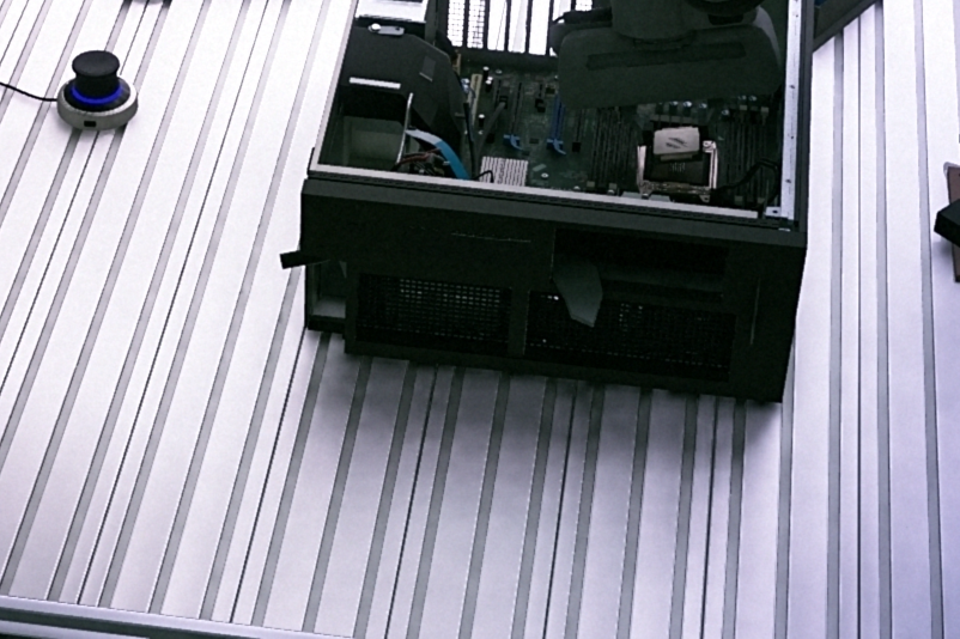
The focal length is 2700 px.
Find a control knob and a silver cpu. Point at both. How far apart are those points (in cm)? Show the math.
Control knob: pixel (103, 98), depth ≈ 256.6 cm
Silver cpu: pixel (664, 144), depth ≈ 247.2 cm
Difference in the image plane ≈ 52.5 cm
Depth difference = 256.6 − 247.2 = 9.4 cm
Straight-line distance = √(difference in the image plane² + depth difference²) = √(52.5² + 9.4²) = 53.3 cm
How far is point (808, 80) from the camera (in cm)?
235.3
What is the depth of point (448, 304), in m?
2.280
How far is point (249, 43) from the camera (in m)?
2.686
